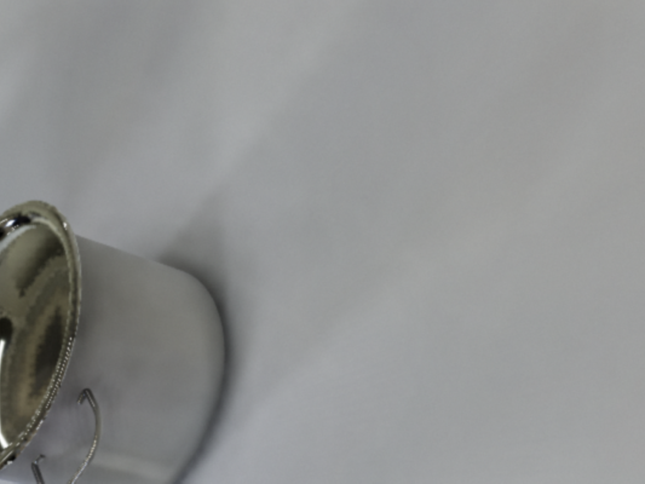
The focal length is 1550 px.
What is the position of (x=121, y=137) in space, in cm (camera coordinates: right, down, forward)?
(-8.3, -4.3, 64.0)

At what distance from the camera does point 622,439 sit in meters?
0.417

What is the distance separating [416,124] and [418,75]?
0.018 meters

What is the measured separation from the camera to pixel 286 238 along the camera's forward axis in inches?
21.42

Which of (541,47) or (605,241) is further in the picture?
(541,47)

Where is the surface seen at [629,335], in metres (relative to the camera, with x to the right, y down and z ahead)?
(0.084, 0.026, 0.425)

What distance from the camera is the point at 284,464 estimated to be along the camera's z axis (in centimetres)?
51.1

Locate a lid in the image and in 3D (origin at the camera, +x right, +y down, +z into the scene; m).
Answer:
(13, 382), at (-0.101, 0.046, 0.506)

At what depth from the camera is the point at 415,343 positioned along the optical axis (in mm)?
483

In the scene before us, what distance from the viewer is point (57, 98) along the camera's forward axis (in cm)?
68.8

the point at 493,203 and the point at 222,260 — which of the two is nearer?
the point at 493,203

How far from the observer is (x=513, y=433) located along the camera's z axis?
1.459 feet

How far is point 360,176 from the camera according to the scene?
52.5 cm

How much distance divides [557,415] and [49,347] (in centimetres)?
16.8

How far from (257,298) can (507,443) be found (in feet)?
0.433

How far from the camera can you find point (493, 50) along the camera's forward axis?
49.6 centimetres

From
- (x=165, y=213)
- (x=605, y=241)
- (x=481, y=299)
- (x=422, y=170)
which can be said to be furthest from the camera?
(x=165, y=213)

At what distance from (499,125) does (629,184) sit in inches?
2.29
